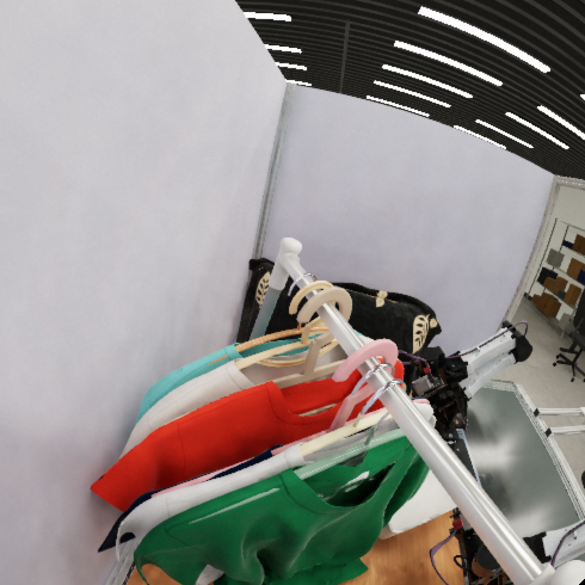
(1) Which has the lower depth value, the metal clothes rail located at (455,484) or the spot at pixel (300,505)?
Solution: The metal clothes rail located at (455,484)
(2) Estimate how far from the lens the light green hanger located at (319,463) is.
Solution: 9.0 inches
(3) Which has more distance from the camera: the spot at pixel (345,385) or the pink hanger located at (364,353)?
Solution: The spot at pixel (345,385)
